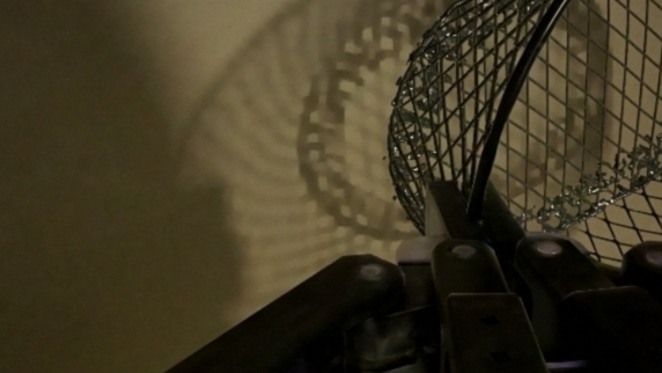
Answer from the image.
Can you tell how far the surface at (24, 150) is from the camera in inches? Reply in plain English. The surface at (24, 150) appears at a camera distance of 11.8 inches.
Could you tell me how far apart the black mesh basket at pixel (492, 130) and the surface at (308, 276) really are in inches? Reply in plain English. The estimated distance from the surface at (308, 276) to the black mesh basket at pixel (492, 130) is 8.5 inches.
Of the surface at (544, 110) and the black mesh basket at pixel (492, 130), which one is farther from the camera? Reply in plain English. From the camera's viewpoint, the farther of the black mesh basket at pixel (492, 130) and the surface at (544, 110) is the surface at (544, 110).
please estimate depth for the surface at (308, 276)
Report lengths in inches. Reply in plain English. The distance between the camera and the surface at (308, 276) comes out to 13.7 inches.
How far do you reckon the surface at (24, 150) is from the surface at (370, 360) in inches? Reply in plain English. A string stretched from the surface at (24, 150) to the surface at (370, 360) would measure 8.9 inches.
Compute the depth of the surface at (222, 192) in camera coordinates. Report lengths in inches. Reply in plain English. Seen from the camera, the surface at (222, 192) lies at a depth of 12.7 inches.
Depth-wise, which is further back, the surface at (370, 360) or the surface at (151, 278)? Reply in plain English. Measured from the camera, the farther of the surface at (370, 360) and the surface at (151, 278) is the surface at (151, 278).
